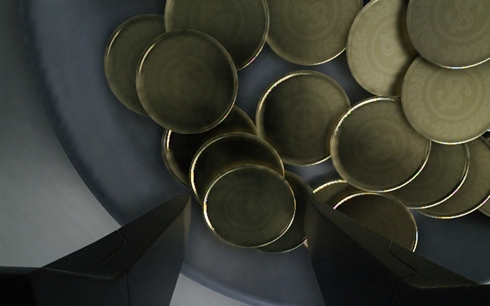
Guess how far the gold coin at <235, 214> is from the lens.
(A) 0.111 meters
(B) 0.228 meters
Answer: A
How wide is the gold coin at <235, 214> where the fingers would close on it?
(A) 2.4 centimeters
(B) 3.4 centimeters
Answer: B
